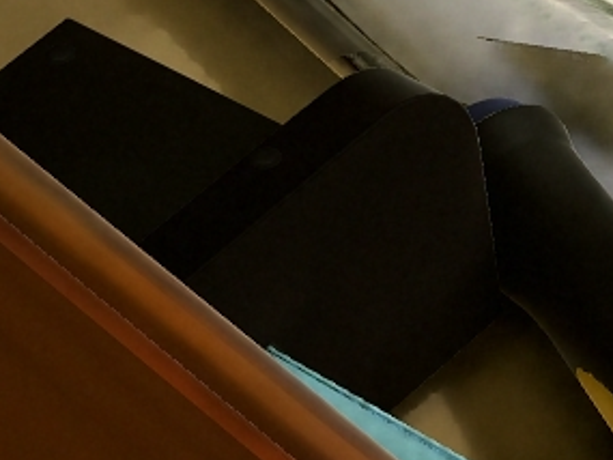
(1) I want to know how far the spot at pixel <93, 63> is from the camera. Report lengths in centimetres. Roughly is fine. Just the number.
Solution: 64
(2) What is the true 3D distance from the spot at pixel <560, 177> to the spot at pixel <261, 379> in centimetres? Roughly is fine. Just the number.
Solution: 20
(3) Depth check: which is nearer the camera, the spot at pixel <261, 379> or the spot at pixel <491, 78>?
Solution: spot at pixel <261, 379>
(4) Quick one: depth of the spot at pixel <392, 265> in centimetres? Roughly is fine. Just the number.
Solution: 64
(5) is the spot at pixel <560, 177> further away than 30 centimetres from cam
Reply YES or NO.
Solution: YES
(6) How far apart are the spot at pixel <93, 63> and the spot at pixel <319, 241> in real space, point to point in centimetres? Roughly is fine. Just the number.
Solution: 4
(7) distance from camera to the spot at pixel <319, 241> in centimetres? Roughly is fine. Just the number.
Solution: 63
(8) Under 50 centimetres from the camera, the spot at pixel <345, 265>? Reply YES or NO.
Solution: NO
